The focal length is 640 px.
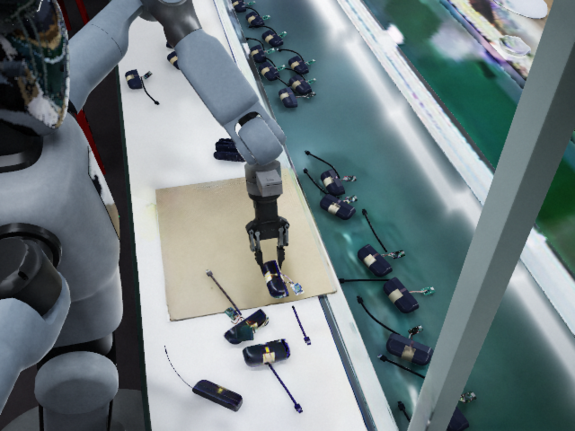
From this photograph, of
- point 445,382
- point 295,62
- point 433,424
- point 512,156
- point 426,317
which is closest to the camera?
point 512,156

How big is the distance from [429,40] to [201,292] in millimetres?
1435

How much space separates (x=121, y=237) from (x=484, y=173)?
4.887 feet

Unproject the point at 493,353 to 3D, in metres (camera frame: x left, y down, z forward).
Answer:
(-0.437, 0.292, 1.359)

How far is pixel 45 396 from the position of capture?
43.74 inches

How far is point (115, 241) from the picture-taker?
3.361 feet

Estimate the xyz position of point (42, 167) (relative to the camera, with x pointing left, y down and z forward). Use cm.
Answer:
(33.4, -6.6, 87.5)

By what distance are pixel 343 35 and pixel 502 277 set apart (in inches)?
71.47

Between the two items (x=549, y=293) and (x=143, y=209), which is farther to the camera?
(x=143, y=209)

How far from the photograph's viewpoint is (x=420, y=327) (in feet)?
4.508

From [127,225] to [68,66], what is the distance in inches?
73.70

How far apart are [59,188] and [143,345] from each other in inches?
21.48

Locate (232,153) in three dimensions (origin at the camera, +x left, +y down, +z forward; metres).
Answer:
(0.151, -0.168, 1.752)

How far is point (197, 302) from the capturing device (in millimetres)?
1400

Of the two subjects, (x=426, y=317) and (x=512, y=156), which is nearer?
(x=512, y=156)

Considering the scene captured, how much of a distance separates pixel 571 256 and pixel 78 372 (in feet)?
3.833

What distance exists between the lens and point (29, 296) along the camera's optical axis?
77.9 centimetres

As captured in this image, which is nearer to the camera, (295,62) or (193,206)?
(193,206)

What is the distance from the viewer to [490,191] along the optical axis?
2.226 ft

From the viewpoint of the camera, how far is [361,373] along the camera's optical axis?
1.275m

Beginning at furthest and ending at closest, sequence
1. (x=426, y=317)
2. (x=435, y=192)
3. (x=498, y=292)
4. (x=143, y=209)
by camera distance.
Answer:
(x=435, y=192) > (x=143, y=209) > (x=426, y=317) > (x=498, y=292)

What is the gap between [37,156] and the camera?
0.886 metres

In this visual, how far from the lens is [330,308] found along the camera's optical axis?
55.10 inches
